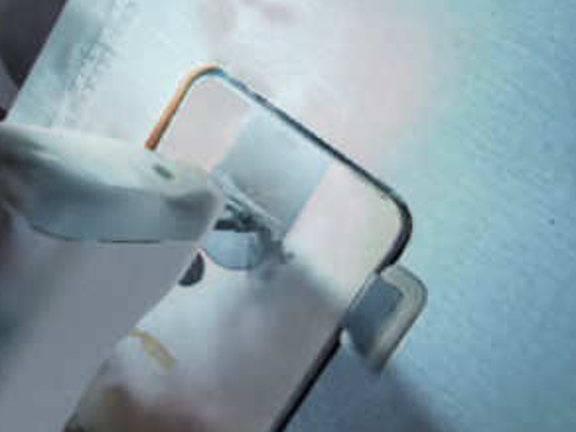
what is distance of the white sewing machine located at (180, 239) to the camera
Use centimeters. Leave out the unit. -> 42.3
Say the depth of the point at (367, 263). Use centimeters. Leave out the unit. -> 53.7
Next, the distance between the point at (75, 135) and the white sewing machine located at (180, 239). Use centimeters. Leave out the unit. -> 6.8
